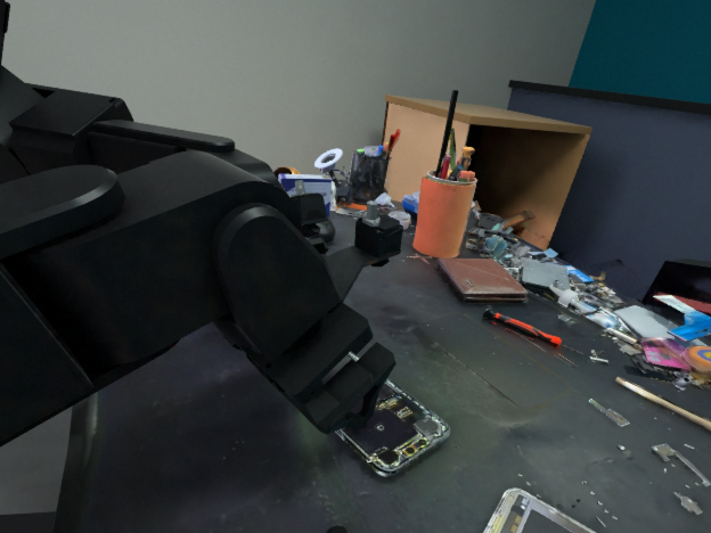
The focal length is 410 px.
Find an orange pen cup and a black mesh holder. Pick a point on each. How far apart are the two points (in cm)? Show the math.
Orange pen cup: pixel (447, 196), depth ≈ 63.1 cm
Black mesh holder: pixel (368, 183), depth ≈ 88.7 cm
Offset in the image plane ≈ 16.3 cm
Depth offset = 88.7 − 63.1 = 25.6 cm
Straight-line distance = √(offset in the image plane² + depth offset²) = √(16.3² + 25.6²) = 30.3 cm
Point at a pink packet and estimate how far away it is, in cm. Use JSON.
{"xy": [667, 355], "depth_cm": 48.5}
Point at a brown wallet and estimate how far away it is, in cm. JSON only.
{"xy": [481, 277], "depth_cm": 58.8}
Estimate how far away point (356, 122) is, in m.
1.765
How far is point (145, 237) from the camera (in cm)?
15.7
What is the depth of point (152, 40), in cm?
136.2
